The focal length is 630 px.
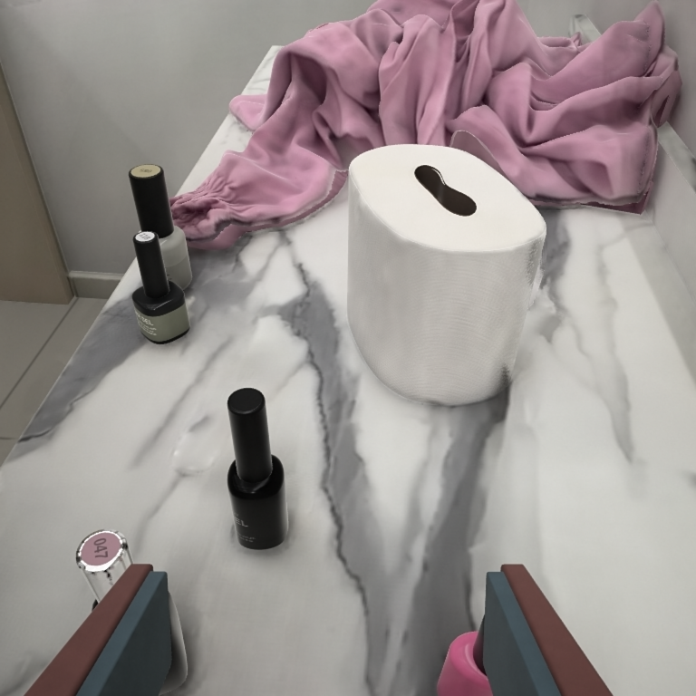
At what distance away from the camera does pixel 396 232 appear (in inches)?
12.49

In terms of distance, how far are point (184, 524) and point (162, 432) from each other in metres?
0.064

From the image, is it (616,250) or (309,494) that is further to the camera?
(616,250)

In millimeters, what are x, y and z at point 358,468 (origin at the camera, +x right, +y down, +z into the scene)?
(6, 64, 339)

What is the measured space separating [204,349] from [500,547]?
0.220 metres

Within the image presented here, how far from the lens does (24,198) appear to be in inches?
64.35

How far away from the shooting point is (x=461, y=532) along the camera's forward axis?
31.0 cm

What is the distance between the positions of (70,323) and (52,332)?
0.055 metres

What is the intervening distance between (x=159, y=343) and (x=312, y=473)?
0.480 feet

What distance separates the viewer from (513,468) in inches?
13.40

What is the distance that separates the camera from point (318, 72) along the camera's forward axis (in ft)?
1.907

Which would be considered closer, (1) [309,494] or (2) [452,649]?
(2) [452,649]

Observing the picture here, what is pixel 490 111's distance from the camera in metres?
0.550

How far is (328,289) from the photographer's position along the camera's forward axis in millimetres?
465

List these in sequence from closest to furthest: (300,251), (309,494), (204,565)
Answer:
1. (204,565)
2. (309,494)
3. (300,251)

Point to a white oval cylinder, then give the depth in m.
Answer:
[420, 286], 0.324 m

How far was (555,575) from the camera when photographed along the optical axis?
29.3cm

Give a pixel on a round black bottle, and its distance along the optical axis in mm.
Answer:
(264, 520), 285 mm

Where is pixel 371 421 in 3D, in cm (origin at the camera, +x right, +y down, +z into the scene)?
(1.3, 4.3, 36.5)
